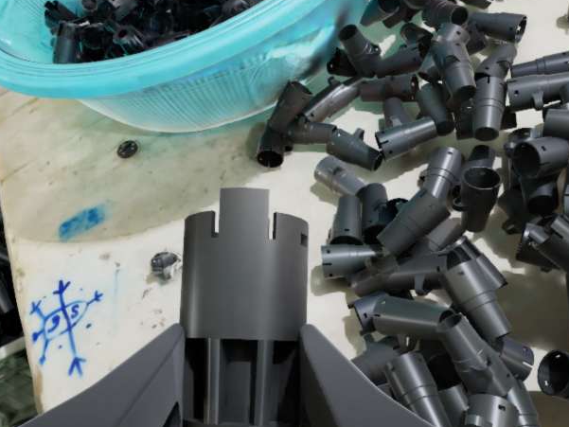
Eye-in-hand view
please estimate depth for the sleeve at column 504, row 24 Approx. 18.2 inches.
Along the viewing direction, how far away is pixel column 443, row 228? Approx. 14.5 inches.
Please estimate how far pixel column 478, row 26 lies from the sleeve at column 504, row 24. Approx. 0.8 inches.
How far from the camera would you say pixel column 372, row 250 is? Approx. 15.3 inches.
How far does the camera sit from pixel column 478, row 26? Approx. 18.6 inches.
